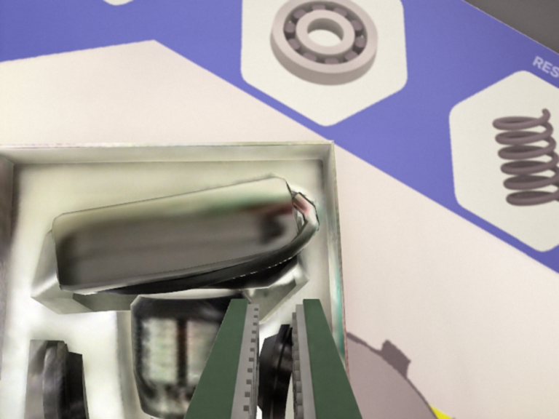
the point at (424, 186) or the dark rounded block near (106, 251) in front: the dark rounded block near (106, 251)
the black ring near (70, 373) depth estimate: 13.2 cm
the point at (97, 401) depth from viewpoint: 13.4 cm
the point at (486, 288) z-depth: 19.5 cm
